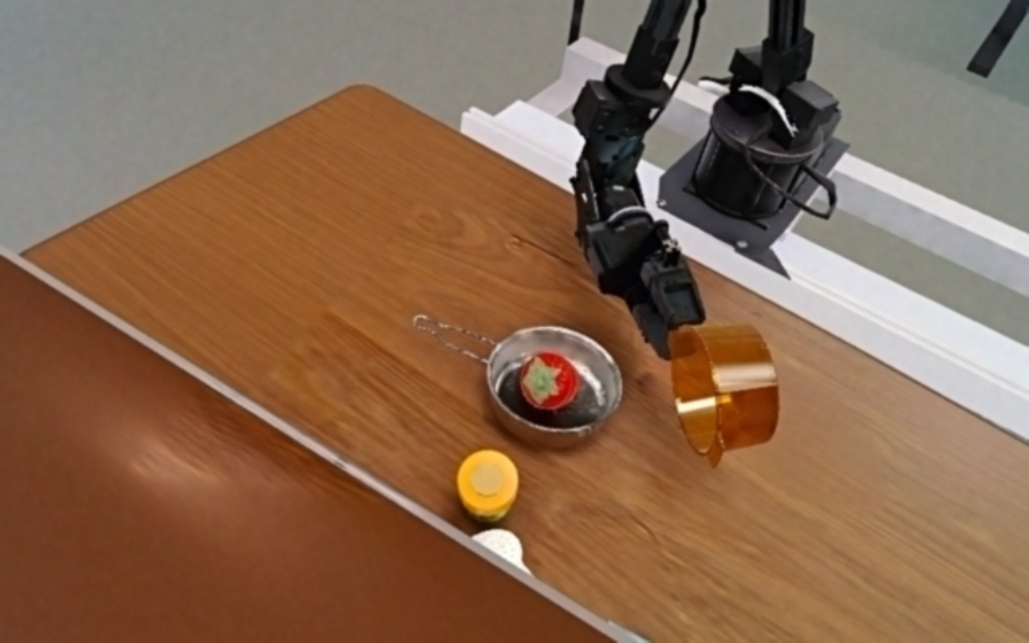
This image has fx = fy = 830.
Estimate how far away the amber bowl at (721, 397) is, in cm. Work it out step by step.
Actual size ≈ 7.7 cm
Edge pixels: (717, 324), (733, 449)
Size in the image = √((733 − 717)² + (449 − 324)²) = 126 px
Depth = focal length × actual size / size in the image = 830 × 7.7 / 126 = 50.7 cm
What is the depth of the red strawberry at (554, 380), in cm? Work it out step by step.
Actual size ≈ 4.0 cm
Edge pixels: (521, 380), (578, 380)
Size in the image = 578 − 521 = 57 px
Depth = focal length × actual size / size in the image = 830 × 4.0 / 57 = 58.2 cm
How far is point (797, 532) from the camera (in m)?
0.557
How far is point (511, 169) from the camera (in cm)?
79.5
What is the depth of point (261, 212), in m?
0.706
